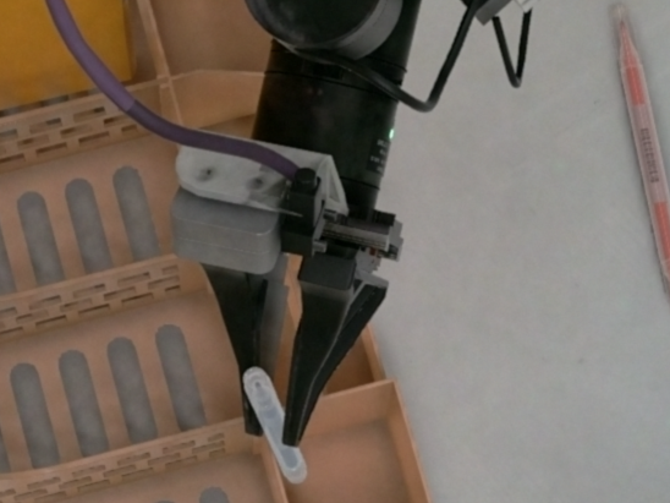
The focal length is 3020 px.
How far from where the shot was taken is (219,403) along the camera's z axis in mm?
1410

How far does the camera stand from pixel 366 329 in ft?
4.583

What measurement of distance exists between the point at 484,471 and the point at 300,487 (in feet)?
0.285

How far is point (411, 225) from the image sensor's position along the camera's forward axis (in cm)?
144.5

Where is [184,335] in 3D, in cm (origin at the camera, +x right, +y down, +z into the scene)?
(-7.2, 4.0, 143.0)

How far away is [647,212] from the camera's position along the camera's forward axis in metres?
1.449

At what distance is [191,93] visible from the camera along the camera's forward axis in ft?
4.567

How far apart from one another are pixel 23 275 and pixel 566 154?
26.7cm

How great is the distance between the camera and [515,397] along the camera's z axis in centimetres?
142.7

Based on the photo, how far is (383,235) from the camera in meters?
1.198

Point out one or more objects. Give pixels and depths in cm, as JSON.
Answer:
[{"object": "orange red pen", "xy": [641, 96], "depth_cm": 145.1}]

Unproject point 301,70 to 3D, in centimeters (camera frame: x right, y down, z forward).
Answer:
(-1.4, -7.3, 122.5)

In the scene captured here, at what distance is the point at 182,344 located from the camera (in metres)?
1.429
